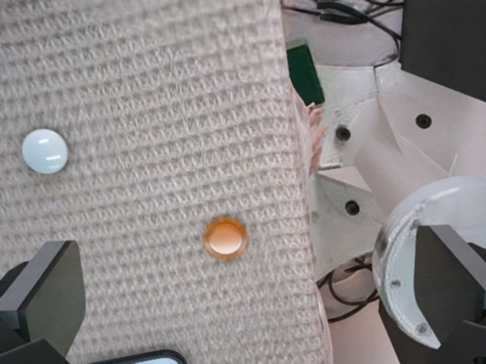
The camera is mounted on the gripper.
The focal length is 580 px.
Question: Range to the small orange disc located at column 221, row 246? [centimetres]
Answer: In camera coordinates, the small orange disc located at column 221, row 246 has a depth of 38 centimetres.

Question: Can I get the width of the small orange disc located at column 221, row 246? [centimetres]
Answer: The width of the small orange disc located at column 221, row 246 is 3 centimetres.

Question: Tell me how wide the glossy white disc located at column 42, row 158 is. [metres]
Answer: For the glossy white disc located at column 42, row 158, the width is 0.03 metres.

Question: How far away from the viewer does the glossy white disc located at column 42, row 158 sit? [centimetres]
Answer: Seen from the camera, the glossy white disc located at column 42, row 158 lies at a depth of 36 centimetres.

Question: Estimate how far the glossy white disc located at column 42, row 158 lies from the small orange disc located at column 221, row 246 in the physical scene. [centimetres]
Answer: The actual distance between the small orange disc located at column 221, row 246 and the glossy white disc located at column 42, row 158 is close to 13 centimetres.

